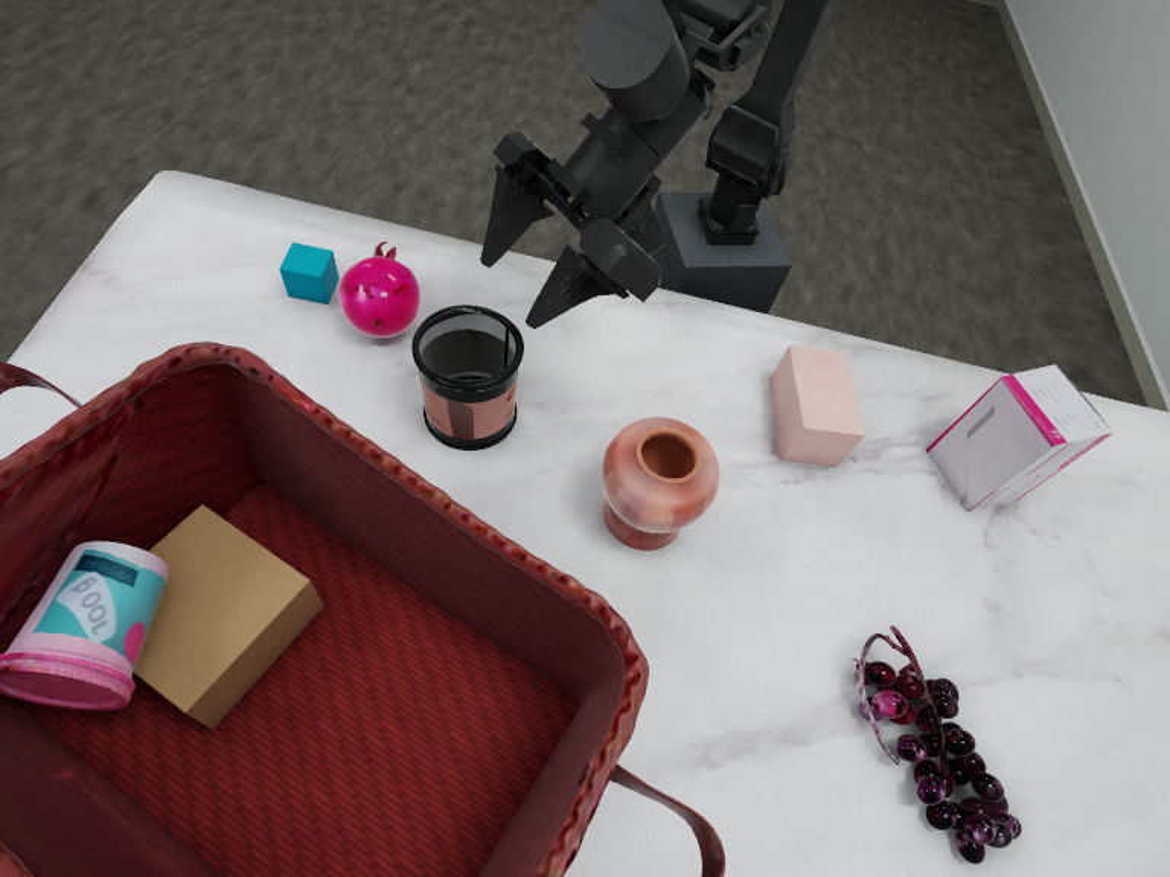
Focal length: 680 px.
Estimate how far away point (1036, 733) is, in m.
0.551
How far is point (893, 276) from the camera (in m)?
1.989
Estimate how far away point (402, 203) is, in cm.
187.8
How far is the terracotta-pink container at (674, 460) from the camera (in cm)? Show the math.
Physical span: about 9.1 cm
Edge pixels: (603, 484), (718, 484)
Apparent span = 718 - 603 = 115 px
Distance from the camera = focal length * physical span / apparent span = 680 * 9.1 / 115 = 53.8 cm
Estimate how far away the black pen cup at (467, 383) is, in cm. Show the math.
Physical span: about 13.2 cm
Edge pixels: (467, 304), (467, 450)
Apparent span = 450 - 304 = 146 px
Distance from the camera = focal length * physical span / apparent span = 680 * 13.2 / 146 = 61.5 cm
